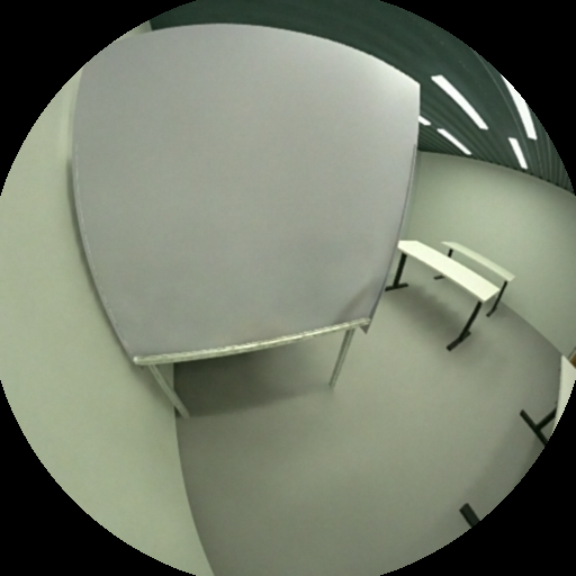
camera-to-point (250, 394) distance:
1393 mm
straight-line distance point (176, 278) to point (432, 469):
1862 mm
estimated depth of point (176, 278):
631 mm
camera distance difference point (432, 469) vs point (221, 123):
335 mm
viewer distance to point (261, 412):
1270 mm
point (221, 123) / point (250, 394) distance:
1580 mm
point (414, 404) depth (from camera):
1277 mm
